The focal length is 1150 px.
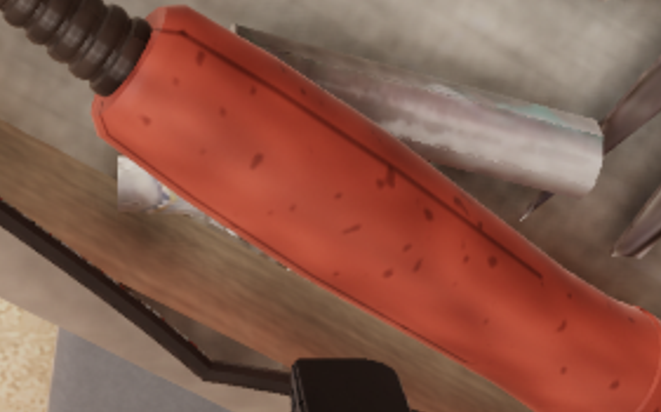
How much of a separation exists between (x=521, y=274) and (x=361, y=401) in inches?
5.88

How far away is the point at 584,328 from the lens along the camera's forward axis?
238 millimetres

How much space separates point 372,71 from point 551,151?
42 millimetres

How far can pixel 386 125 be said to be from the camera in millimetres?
241

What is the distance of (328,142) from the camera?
0.21m

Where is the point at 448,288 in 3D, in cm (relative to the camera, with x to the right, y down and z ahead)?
(2.2, 1.5, 22.3)

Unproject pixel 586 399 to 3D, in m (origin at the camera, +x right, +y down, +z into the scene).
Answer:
(0.051, 0.038, 0.242)

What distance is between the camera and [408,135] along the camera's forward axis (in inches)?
9.55

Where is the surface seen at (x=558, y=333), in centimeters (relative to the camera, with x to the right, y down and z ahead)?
(4.4, 2.5, 23.5)

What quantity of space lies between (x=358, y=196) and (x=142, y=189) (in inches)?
2.11

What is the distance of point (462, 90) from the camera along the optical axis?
0.25 meters

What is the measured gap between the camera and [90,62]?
0.652 feet

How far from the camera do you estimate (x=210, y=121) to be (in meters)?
0.20

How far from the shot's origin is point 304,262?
218 millimetres

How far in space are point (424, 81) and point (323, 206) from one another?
0.05 m

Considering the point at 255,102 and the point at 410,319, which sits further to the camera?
the point at 410,319

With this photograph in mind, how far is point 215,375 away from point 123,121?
0.05 m

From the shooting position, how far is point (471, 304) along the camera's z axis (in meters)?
0.23
